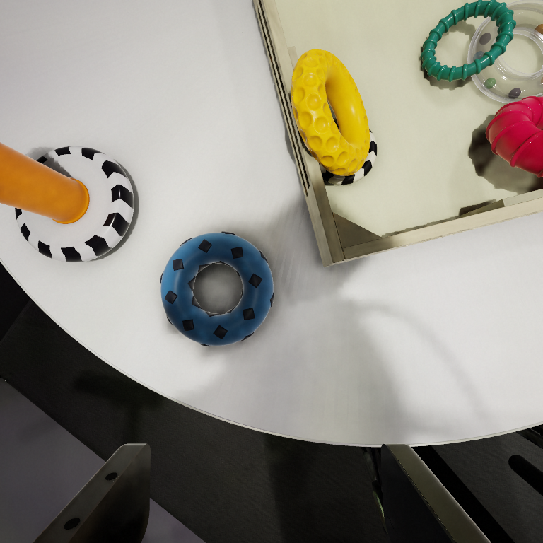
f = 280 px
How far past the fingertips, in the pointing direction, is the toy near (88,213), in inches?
6.2

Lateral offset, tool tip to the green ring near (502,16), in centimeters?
17.8 right

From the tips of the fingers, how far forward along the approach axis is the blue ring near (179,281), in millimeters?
151

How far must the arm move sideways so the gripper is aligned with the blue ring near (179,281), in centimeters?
7.4 left

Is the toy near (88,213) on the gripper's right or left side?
left

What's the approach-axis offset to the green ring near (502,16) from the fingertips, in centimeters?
12.8

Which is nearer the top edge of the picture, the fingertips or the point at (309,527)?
the fingertips

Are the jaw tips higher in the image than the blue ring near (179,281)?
no

